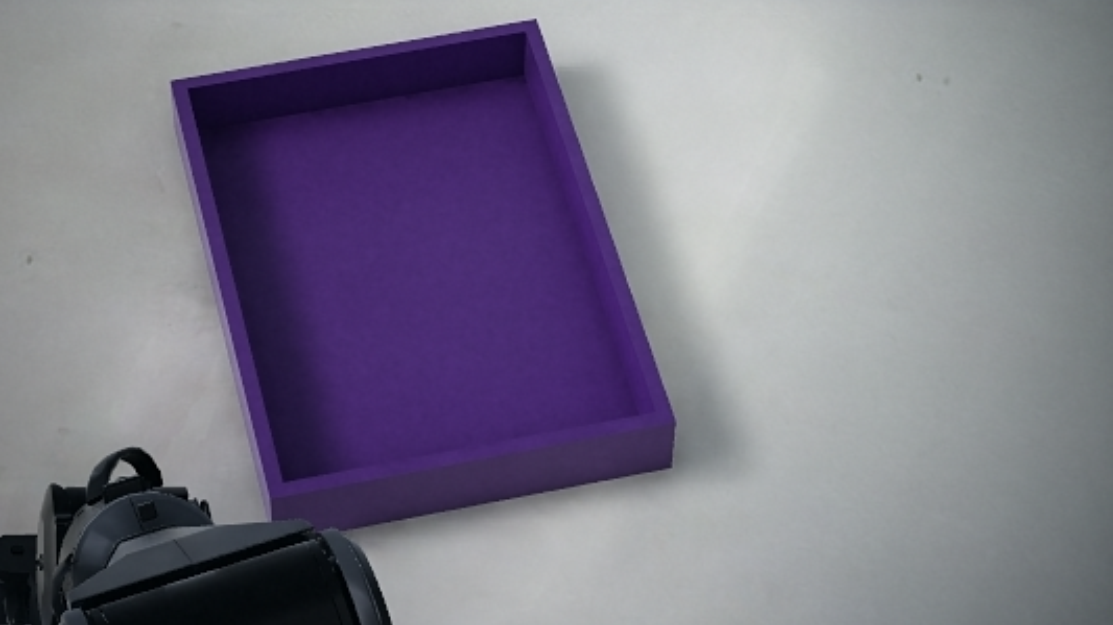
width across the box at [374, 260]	0.21 m
